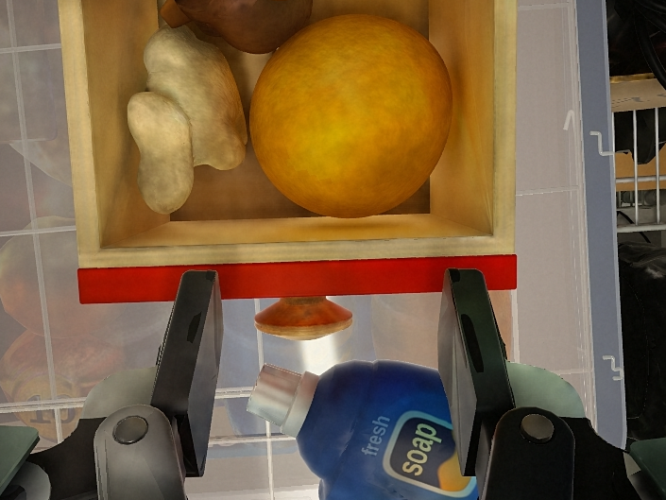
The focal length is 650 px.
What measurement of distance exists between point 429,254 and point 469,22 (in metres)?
0.069

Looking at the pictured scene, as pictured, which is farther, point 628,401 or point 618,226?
point 628,401

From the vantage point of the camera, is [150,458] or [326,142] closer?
[150,458]

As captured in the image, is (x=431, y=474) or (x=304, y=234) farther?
(x=431, y=474)

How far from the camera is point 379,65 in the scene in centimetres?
18.7

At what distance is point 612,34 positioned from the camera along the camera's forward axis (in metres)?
0.420

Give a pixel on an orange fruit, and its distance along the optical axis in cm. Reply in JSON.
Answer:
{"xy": [330, 113], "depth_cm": 18.7}

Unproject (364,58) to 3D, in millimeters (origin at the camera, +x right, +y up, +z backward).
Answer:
(9, 55, -188)

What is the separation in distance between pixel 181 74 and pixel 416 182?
0.259 ft

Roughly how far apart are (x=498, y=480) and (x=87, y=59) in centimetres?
13.4

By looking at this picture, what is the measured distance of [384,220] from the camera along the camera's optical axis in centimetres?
22.6

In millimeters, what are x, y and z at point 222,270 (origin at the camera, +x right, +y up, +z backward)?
(-28, -5, -167)

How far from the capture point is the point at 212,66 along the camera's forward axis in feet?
0.668

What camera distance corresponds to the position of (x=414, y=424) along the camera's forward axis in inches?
8.86

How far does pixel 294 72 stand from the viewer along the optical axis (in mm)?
193

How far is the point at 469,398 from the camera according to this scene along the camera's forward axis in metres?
0.114

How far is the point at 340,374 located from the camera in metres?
0.236

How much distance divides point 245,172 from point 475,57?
0.338 ft
